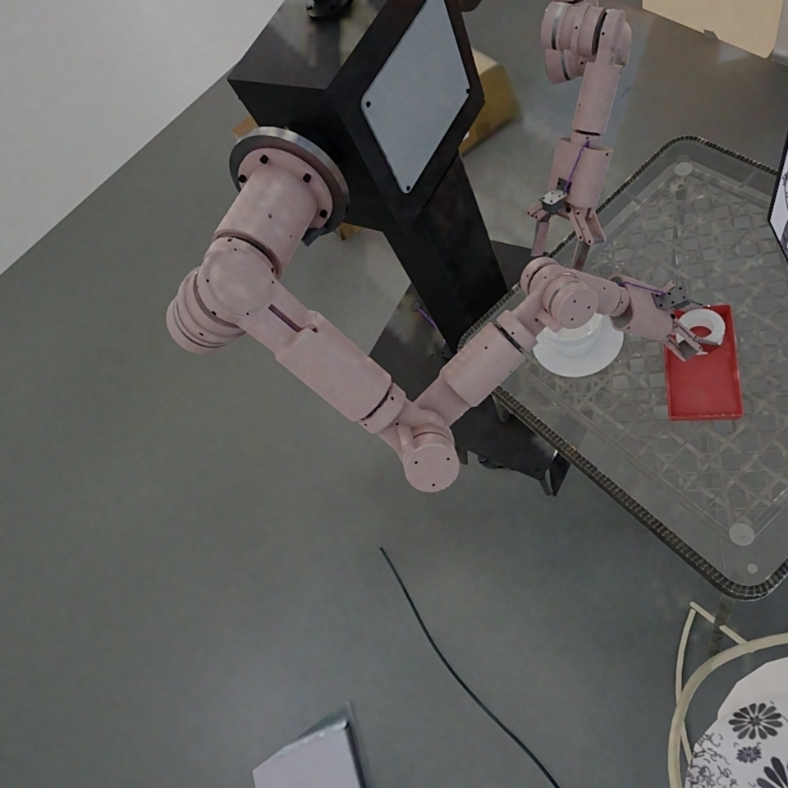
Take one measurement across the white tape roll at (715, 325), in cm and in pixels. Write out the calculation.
Actual size ≈ 6.5 cm
Edge pixels: (686, 312), (723, 333)
Size in the image = √((723 - 686)² + (333 - 312)²) = 43 px
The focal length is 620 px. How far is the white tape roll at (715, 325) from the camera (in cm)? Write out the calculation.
Distance from the camera = focal length × actual size / size in the image = 620 × 6.5 / 43 = 93.7 cm
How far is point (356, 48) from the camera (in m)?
0.759
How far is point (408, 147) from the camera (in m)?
0.901
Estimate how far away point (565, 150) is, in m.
0.911
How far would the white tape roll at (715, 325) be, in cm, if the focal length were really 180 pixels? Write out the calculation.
Distance from the camera = focal length × actual size / size in the image = 180 × 6.5 / 43 = 27.2 cm
